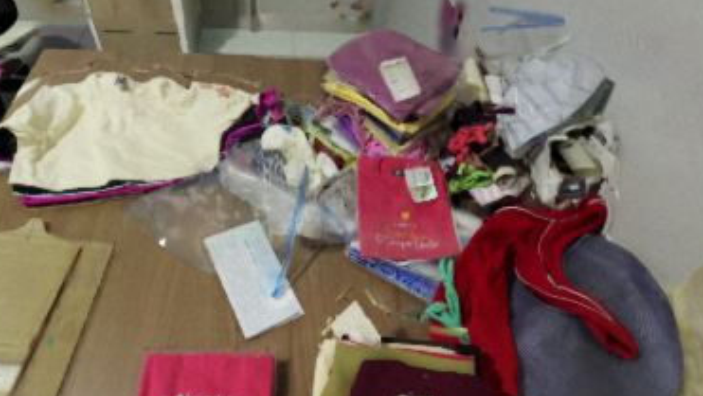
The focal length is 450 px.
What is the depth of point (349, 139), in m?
0.946
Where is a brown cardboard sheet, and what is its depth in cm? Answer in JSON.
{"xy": [65, 317], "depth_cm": 72.3}
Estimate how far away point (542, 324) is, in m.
0.748
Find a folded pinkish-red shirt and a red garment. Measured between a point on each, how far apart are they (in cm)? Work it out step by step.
Folded pinkish-red shirt: at (398, 216), depth ≈ 87.2 cm
Red garment: at (480, 300), depth ≈ 75.2 cm
Gap in the image plane ≈ 17.5 cm
Depth gap = 87.2 − 75.2 = 12.0 cm
Straight-line distance = √(gap in the image plane² + depth gap²) = √(17.5² + 12.0²) = 21.2 cm
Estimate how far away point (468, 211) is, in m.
0.914
